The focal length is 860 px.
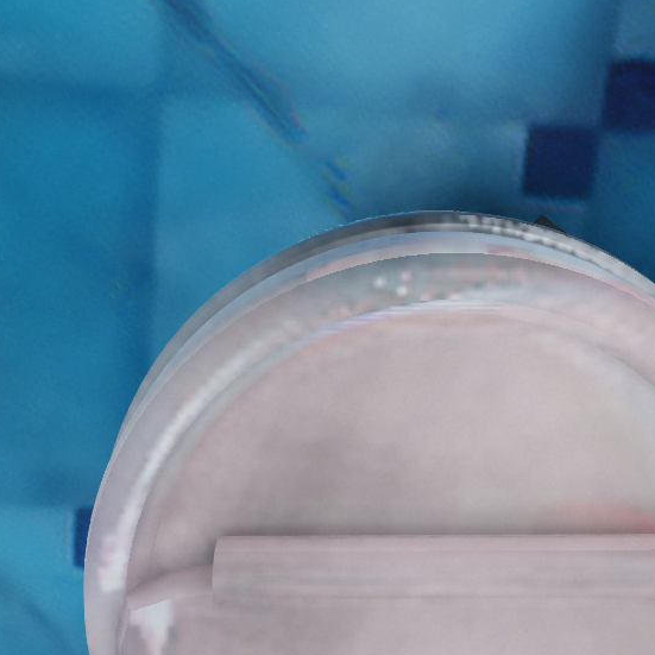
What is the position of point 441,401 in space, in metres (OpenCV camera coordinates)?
(0.013, 0.008, 0.096)

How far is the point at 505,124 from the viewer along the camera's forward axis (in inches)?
9.01

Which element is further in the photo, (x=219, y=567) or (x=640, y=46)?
(x=640, y=46)

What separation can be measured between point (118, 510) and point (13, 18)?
17.9 centimetres

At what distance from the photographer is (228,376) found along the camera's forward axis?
92mm

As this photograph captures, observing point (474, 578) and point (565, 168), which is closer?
point (474, 578)

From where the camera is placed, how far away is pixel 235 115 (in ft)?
0.761

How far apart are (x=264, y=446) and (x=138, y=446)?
0.046ft

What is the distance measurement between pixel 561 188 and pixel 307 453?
15.7 cm

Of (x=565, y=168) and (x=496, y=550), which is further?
(x=565, y=168)

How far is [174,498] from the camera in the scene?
0.099 meters

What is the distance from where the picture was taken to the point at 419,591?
0.092 meters

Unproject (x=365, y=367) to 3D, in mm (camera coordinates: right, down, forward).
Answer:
(4, 5, 96)

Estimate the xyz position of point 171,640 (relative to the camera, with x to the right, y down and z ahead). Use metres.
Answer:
(-0.017, 0.034, 0.093)

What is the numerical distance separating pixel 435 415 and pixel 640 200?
158mm

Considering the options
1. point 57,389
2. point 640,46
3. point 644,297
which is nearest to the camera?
point 644,297

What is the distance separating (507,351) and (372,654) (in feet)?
0.118

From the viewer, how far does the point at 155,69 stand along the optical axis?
23.1 cm

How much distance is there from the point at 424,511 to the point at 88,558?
3.8 centimetres

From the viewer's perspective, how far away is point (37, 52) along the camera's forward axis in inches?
9.12

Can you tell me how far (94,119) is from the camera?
0.234 metres

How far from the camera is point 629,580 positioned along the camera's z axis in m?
0.092

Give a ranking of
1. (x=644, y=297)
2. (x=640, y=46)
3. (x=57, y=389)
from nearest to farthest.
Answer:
(x=644, y=297), (x=640, y=46), (x=57, y=389)
